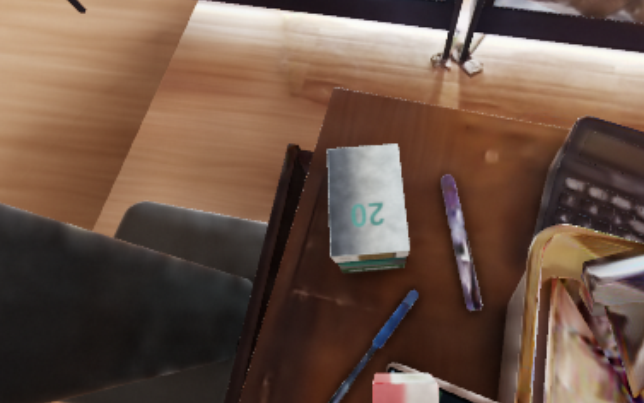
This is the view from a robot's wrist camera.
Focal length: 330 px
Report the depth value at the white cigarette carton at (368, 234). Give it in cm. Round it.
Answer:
23 centimetres
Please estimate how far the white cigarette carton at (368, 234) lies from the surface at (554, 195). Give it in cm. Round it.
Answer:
18 centimetres
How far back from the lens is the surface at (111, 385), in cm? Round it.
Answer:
47 centimetres
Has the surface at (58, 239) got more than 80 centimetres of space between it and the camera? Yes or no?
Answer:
no
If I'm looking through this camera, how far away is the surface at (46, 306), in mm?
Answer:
369 millimetres
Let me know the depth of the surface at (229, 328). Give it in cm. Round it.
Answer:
74 centimetres
